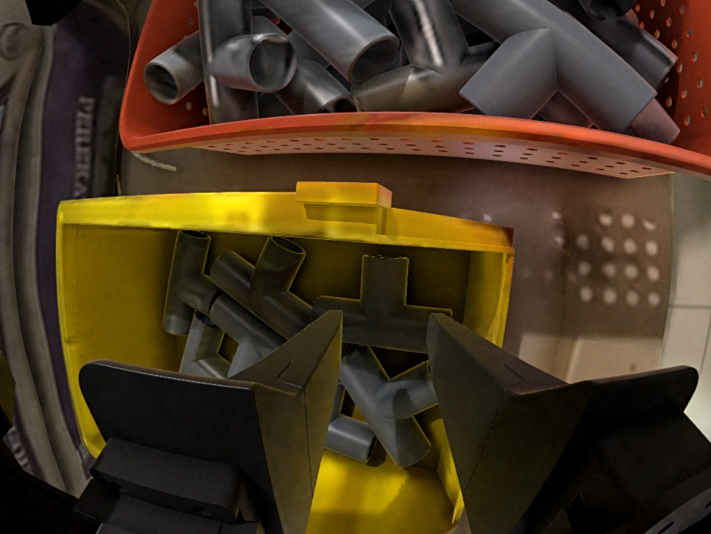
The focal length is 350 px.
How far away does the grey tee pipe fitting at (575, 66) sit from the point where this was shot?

about 3.1 in

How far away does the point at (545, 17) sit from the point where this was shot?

about 3.1 in

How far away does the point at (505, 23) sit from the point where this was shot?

about 3.5 in

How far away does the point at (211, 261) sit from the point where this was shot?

about 8.2 in

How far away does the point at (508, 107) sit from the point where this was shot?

about 3.8 in

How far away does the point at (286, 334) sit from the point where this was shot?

about 6.8 in

